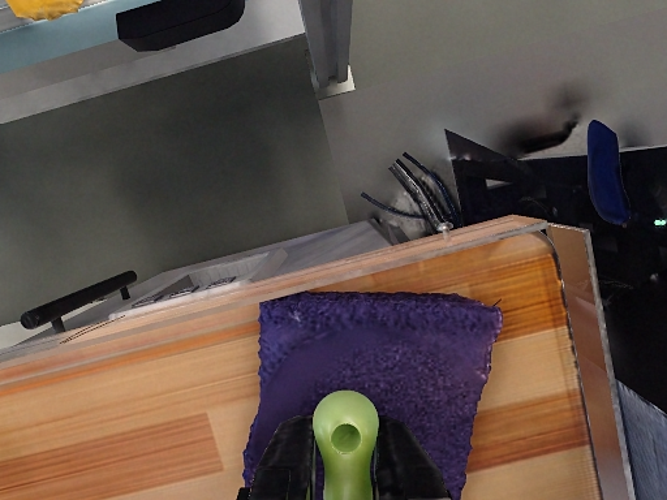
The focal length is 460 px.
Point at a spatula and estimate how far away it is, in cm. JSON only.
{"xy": [349, 412], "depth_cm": 15.7}
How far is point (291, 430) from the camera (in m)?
0.164
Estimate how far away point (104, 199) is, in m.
0.726
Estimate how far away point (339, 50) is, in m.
0.463
